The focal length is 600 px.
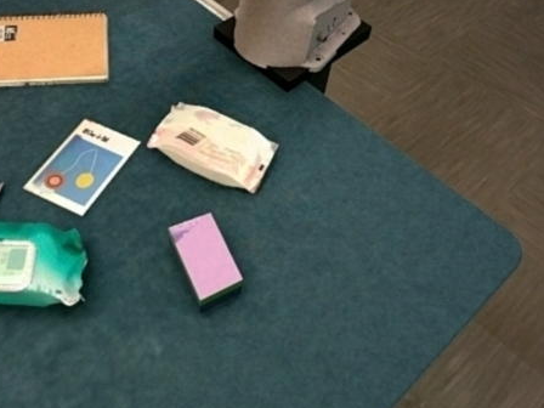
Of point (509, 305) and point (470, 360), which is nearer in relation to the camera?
point (470, 360)

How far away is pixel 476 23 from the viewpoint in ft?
7.62

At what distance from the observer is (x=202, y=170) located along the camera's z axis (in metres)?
0.82

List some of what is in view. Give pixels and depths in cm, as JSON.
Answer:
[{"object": "white tissue pack", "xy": [243, 149], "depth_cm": 82.8}, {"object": "brown spiral notebook", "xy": [69, 45], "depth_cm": 95.3}]

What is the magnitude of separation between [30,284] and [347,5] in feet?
2.16

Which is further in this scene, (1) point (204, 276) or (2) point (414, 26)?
(2) point (414, 26)

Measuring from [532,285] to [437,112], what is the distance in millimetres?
651

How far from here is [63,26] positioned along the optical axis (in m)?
0.98

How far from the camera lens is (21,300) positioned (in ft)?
2.19

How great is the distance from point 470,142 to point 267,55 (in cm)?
120.2

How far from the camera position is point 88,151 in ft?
2.76

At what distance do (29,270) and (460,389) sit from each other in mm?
1151

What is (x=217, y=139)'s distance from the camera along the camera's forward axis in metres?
0.83

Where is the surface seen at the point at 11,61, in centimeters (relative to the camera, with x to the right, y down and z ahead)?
(-40.5, -22.1, 92.0)

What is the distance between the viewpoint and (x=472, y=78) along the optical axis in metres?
2.14

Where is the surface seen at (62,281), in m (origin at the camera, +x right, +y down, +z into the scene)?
(-0.240, 0.088, 0.677)

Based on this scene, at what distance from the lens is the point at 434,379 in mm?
1484

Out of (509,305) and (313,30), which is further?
(509,305)
